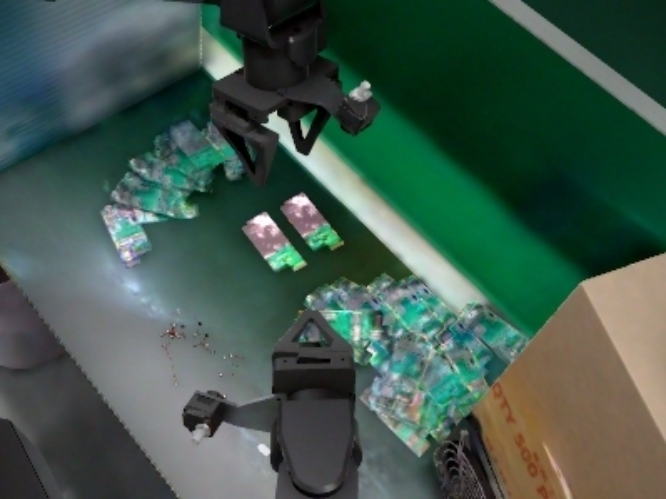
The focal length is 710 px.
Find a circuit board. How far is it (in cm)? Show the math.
Location: (121, 226)
Edge pixels: (112, 240), (141, 225)
Size in the image = √((141 - 112)² + (240 - 225)²) = 33 px
Physical size ≈ 3.9 cm
Depth = focal length · physical size / size in the image = 710 · 3.9 / 33 = 83.9 cm
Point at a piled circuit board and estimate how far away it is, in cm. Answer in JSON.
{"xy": [451, 384], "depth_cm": 80.3}
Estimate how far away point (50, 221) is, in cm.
88.1
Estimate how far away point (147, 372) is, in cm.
79.7
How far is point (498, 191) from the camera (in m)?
0.97
